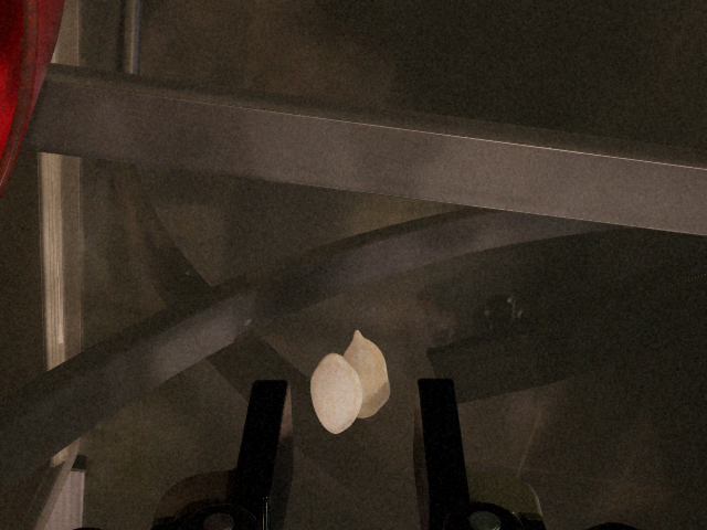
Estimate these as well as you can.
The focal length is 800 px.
- Measure the straight-line distance from the point at (291,437) to the seed at (367,362). A rough figure will do. Spell it out.
- Two centimetres
- Measure how far the point at (435,477) and the point at (454,402) are from each other. A rough figure will do. Spell it out.
- Two centimetres
- Please identify which of the point at (435,477) and the seed at (367,362) is nearest the camera.
- The point at (435,477)
- the depth at the point at (291,437)? A rough figure will do. Spell it out.
- Seventeen centimetres
- How do the point at (56,10) and the point at (270,431) compare, which is closer to the camera?
- The point at (56,10)
- Compute the depth of the point at (420,415) in camera coordinates. A rough figure will do. Spell it out.
- Fifteen centimetres
- What's the depth of the point at (256,440) in this frame? A rough figure will do. Spell it out.
- Fourteen centimetres
- What's the distance from my viewpoint to the point at (454,402)? A rough figure will do. Spell it out.
- Fifteen centimetres
